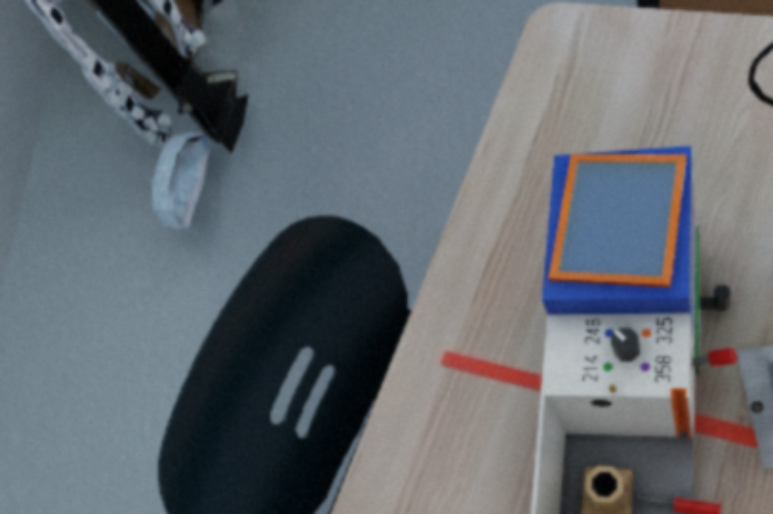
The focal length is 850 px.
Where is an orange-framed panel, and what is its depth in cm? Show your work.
Pixel: (591, 242)
Opposite edges: (561, 210), (677, 225)
Size in the image = sqrt((677 - 561)**2 + (225 - 210)**2) = 117 px
Physical size ~ 11.1 cm
Distance from the camera = focal length * physical size / size in the image = 850 * 11.1 / 117 = 80.6 cm
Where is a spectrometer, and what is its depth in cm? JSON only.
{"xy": [629, 353], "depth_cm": 76.8}
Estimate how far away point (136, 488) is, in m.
1.97
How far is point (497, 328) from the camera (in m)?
1.03
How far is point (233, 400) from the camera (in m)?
1.09
